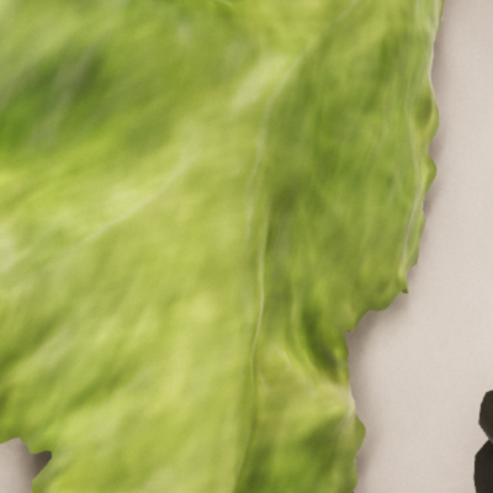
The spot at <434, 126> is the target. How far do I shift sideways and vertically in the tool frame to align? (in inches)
Right: 1.7 inches; up: 1.6 inches.
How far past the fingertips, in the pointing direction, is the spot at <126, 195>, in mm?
12 millimeters.
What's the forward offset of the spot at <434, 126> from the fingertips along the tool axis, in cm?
3.3 centimeters.
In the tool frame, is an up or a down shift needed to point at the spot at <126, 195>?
Up.
